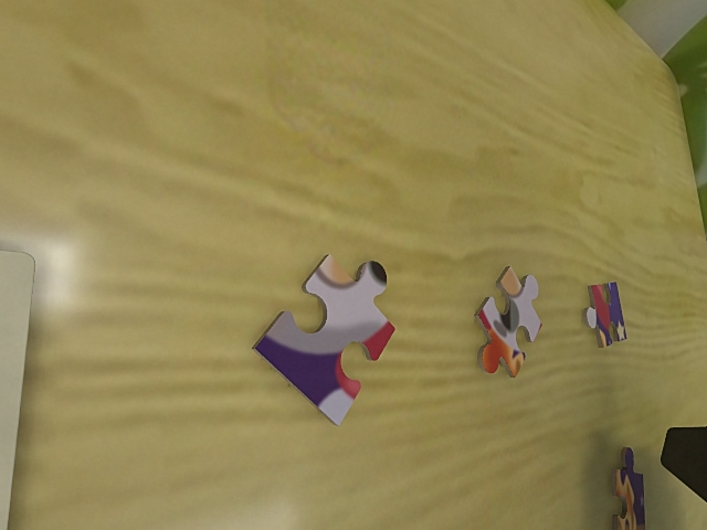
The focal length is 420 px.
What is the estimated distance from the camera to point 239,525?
88 millimetres

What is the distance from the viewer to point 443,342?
13.5 cm

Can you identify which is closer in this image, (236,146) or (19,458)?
(19,458)

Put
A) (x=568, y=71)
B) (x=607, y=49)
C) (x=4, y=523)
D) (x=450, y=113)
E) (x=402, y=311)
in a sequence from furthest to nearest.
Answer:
(x=607, y=49) → (x=568, y=71) → (x=450, y=113) → (x=402, y=311) → (x=4, y=523)

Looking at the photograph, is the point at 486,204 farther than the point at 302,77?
Yes

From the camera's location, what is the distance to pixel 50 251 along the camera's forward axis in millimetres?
75

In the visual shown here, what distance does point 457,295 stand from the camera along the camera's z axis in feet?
0.470

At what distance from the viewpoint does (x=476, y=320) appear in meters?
0.147

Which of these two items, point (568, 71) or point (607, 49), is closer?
point (568, 71)

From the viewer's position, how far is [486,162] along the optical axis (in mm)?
167

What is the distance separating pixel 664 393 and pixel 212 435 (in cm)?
26.4

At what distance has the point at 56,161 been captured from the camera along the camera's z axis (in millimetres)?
78

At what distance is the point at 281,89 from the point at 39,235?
2.59 inches

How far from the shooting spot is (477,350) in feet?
0.476

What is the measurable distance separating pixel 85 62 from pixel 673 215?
0.365 metres

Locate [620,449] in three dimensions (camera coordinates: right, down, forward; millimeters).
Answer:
(125, 87, 199)

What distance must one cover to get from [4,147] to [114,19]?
36 millimetres

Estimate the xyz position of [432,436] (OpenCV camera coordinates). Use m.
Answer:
(0.023, 0.051, 0.126)

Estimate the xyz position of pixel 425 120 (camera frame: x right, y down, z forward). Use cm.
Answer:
(2.5, -5.0, 14.7)

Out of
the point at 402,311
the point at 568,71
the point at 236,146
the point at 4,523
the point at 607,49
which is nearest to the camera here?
the point at 4,523

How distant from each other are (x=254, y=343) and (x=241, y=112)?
0.056 meters

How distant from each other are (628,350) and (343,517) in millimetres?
190

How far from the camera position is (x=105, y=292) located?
0.079 metres
